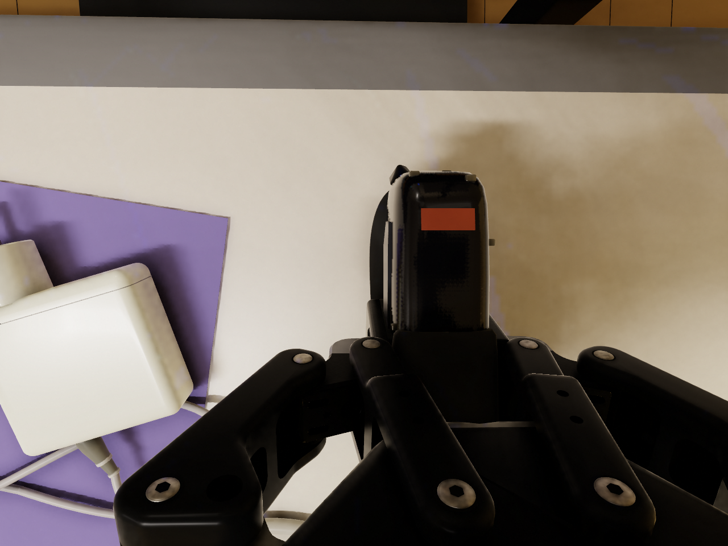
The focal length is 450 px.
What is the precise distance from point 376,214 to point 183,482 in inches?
4.54

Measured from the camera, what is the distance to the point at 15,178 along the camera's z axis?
0.206 meters

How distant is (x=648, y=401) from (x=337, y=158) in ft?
0.512

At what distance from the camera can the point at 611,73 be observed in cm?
21.5

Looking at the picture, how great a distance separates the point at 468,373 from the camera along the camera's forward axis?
12.6 cm

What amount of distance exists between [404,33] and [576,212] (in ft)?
0.388

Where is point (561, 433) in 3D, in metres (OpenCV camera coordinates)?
(0.036, 0.030, 0.084)

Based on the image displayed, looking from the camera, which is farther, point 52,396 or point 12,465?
point 12,465

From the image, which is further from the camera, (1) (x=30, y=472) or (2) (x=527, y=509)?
(1) (x=30, y=472)

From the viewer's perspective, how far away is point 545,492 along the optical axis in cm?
7.9

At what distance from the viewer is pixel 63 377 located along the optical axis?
0.614 feet

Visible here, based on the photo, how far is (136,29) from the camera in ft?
0.674

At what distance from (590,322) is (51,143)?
26.9cm

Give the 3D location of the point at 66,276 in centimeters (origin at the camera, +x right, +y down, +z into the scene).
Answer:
(-13.8, 0.2, 21.1)

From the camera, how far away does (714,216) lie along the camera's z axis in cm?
22.5

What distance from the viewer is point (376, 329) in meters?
0.141

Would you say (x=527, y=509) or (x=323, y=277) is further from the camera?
(x=323, y=277)
